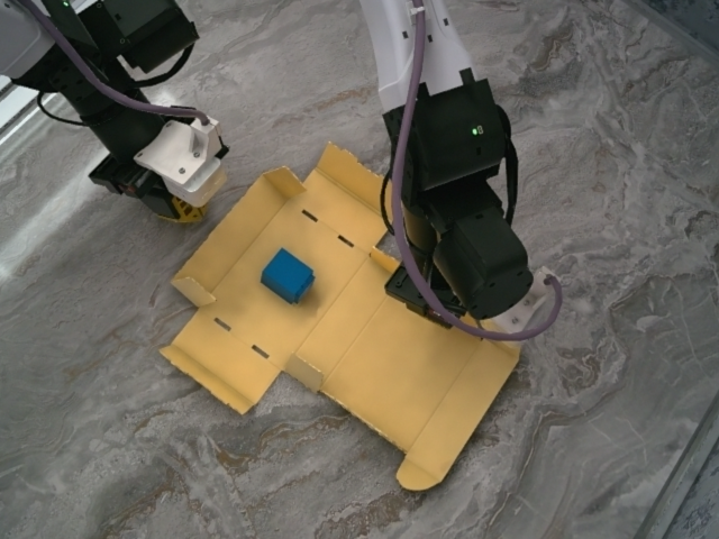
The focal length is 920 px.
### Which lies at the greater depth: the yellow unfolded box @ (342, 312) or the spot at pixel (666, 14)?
the spot at pixel (666, 14)

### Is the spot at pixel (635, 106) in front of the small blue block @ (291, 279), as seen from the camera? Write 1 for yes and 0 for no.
0

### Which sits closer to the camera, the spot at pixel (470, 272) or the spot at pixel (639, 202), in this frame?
the spot at pixel (470, 272)

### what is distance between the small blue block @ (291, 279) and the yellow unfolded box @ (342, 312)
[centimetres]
approximately 6.5 cm

